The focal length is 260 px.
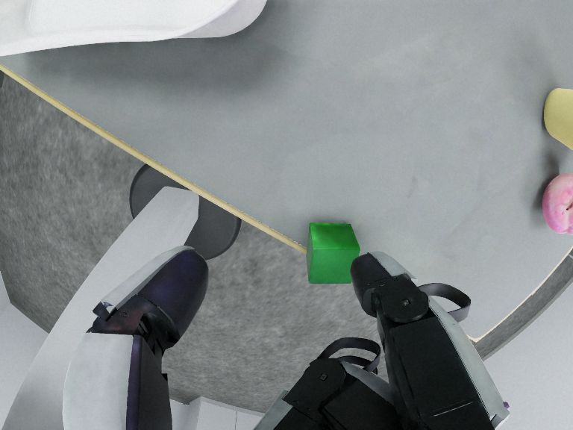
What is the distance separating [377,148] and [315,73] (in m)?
0.078

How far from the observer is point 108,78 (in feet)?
0.533

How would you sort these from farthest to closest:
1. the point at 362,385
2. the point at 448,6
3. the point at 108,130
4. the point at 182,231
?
the point at 182,231 → the point at 108,130 → the point at 448,6 → the point at 362,385

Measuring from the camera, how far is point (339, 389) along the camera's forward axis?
0.075 metres

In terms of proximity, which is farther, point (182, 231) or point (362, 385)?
point (182, 231)

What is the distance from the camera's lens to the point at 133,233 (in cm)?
57.1

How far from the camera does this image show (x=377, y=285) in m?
0.089

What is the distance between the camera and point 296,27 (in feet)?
0.500

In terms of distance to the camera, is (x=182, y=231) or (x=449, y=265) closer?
(x=449, y=265)

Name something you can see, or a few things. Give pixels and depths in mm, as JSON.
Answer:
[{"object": "green cube", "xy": [336, 242], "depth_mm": 208}]

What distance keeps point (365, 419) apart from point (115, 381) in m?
0.074

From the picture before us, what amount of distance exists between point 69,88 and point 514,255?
563 millimetres

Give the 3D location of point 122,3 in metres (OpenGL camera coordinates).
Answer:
(-0.132, 0.170, -0.129)

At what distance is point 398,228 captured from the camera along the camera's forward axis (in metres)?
0.238

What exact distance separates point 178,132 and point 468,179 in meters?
0.270

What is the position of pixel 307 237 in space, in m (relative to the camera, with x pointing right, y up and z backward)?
(0.019, -0.021, -0.242)

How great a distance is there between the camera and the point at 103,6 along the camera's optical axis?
12.7 centimetres

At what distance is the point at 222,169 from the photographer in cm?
20.8
